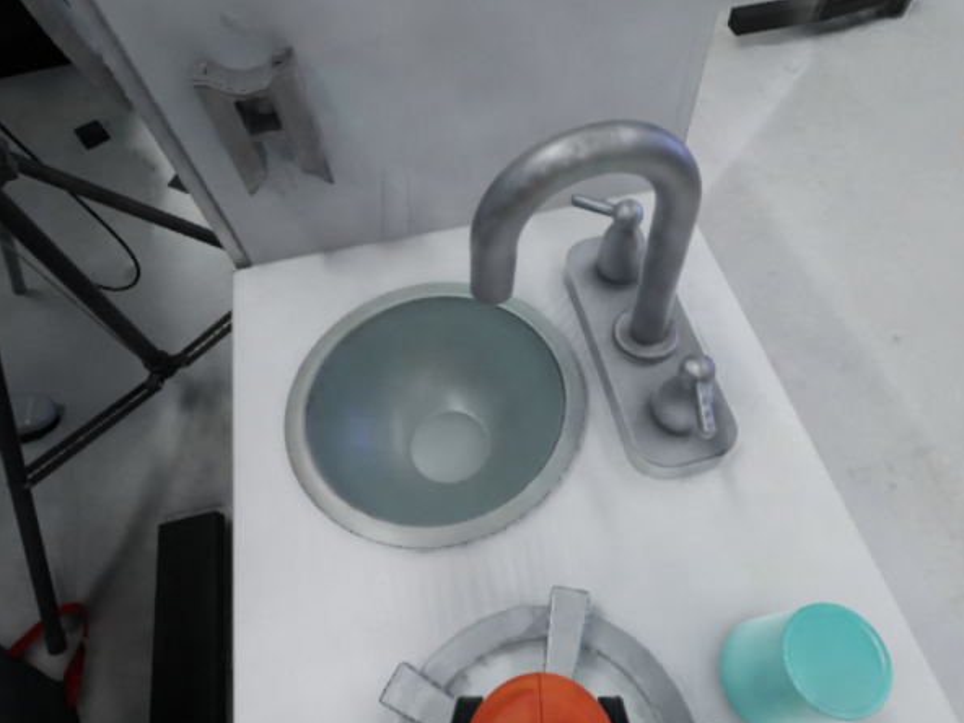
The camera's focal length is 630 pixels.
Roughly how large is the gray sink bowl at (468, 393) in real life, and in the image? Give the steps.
Actual size ≈ 16.3 cm
Opposite edges: (284, 415), (584, 415)
Apparent size = 584 − 284 = 300 px
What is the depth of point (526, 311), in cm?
37.7
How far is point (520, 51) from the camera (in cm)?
32.3
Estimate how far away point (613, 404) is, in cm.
33.9
